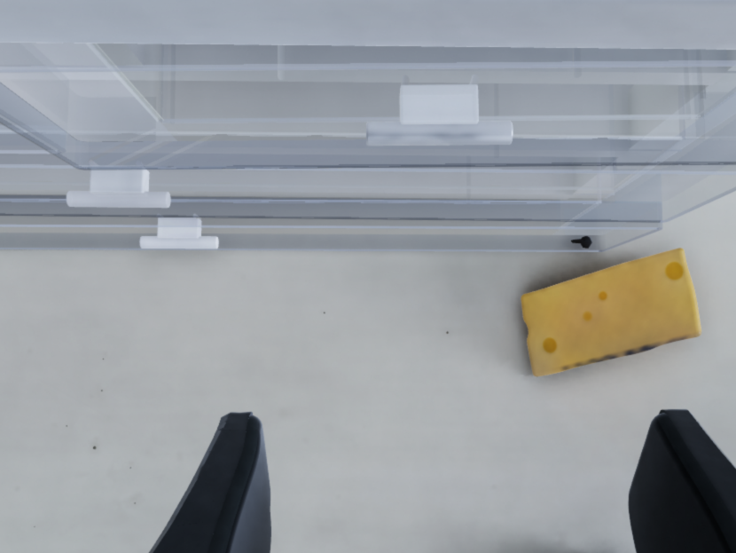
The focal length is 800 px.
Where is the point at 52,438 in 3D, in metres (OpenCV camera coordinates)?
(-0.132, 0.067, 0.333)

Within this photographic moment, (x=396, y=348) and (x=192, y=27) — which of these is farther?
(x=396, y=348)

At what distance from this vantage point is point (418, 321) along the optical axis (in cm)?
33.6

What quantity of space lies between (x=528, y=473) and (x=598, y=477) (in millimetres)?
29

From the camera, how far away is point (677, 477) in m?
0.108

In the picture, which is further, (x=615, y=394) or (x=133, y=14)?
(x=615, y=394)

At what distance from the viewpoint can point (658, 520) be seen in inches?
4.53

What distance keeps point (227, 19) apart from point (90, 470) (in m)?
0.264

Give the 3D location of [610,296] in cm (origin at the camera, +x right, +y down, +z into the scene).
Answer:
(9.4, 0.8, 30.8)

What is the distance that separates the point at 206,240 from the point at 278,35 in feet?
0.619

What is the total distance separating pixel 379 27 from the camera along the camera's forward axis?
11.7 centimetres

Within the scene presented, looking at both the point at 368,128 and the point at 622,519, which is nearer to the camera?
the point at 368,128

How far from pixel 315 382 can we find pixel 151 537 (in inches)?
3.65

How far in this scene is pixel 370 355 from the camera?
33.5cm

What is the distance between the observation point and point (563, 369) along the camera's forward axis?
0.322m

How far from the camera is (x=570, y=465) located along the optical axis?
0.330m

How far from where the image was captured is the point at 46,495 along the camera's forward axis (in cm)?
33.0
